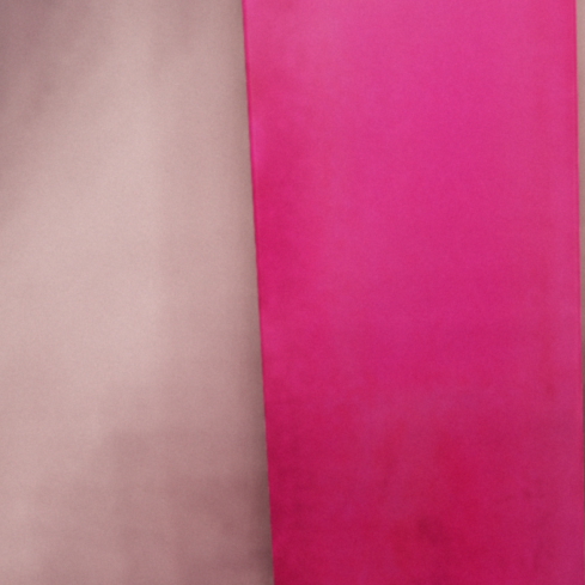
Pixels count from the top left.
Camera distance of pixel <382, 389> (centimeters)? 9.9 cm
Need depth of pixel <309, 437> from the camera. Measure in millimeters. 100 mm
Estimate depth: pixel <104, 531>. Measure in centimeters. 12.4 cm
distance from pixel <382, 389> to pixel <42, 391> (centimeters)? 4.2 cm
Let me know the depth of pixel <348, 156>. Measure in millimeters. 98 mm
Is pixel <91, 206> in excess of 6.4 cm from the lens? Yes
